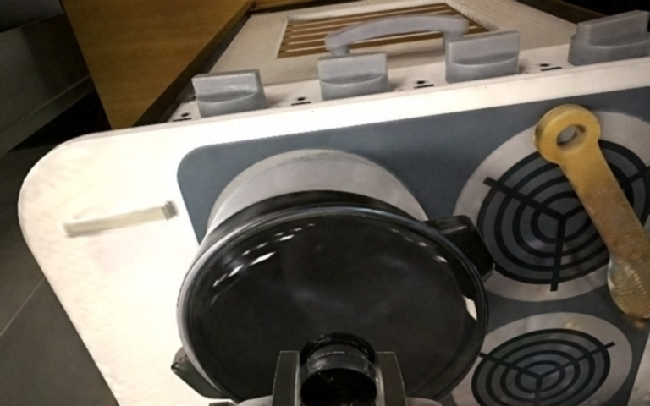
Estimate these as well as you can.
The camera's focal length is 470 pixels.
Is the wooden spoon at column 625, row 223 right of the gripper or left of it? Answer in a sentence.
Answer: The side of the gripper that the wooden spoon is on is the right.
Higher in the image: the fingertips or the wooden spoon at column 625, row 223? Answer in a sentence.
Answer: In the image, the wooden spoon at column 625, row 223 appears higher than the fingertips.
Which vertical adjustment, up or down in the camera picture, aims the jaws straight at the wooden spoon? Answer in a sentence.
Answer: Seen from the hand camera, aiming at the wooden spoon calls for a shift up.
